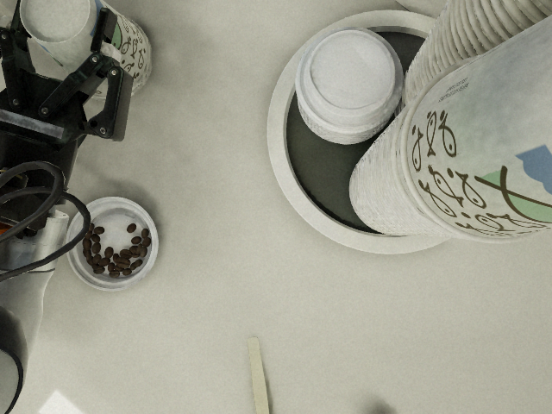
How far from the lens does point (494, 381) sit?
1.660ft

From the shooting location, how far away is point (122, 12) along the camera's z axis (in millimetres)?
541

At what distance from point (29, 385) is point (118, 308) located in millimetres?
121

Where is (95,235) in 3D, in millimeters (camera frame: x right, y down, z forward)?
(-183, 28, 523)

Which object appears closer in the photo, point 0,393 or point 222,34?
point 0,393

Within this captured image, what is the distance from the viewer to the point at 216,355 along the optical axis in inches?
20.46

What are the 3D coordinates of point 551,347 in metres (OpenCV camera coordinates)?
(0.270, 0.137, 0.505)

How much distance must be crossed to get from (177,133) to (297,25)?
16.6 centimetres

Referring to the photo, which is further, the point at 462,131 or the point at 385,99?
the point at 385,99

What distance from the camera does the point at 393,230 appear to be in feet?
1.361

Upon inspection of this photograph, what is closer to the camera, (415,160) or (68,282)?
(415,160)

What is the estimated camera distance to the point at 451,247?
51.4cm

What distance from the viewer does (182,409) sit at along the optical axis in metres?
0.519

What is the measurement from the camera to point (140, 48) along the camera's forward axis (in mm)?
506

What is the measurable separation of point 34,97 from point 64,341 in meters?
0.251

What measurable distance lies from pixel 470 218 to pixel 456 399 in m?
0.358

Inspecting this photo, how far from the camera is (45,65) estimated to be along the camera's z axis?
1.779 feet
